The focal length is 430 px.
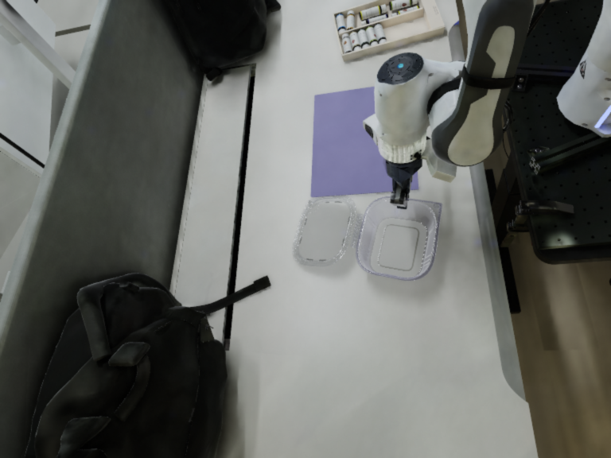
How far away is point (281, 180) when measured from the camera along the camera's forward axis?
1.116 meters

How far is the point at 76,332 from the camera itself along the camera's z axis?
0.703 m

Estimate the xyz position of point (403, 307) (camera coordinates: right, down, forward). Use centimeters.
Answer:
(20.5, 16.4, 90.8)

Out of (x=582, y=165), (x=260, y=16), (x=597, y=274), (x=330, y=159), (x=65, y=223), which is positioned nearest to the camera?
(x=65, y=223)

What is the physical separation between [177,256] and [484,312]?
0.722 meters

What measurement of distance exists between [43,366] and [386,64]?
2.399 feet

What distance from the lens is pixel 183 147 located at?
1210 millimetres

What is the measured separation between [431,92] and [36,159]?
960 millimetres

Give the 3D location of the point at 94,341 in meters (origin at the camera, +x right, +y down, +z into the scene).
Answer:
(-0.313, 0.167, 0.644)

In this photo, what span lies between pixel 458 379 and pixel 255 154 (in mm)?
733

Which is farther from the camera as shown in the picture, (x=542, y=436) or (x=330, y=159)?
(x=542, y=436)

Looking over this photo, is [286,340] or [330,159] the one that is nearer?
[286,340]

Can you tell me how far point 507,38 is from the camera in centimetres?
52.2

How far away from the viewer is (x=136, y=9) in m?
1.038

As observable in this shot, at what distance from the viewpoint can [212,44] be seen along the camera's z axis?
49.04 inches

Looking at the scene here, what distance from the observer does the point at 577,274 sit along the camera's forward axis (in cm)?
152.7

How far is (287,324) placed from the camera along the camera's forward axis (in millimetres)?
952
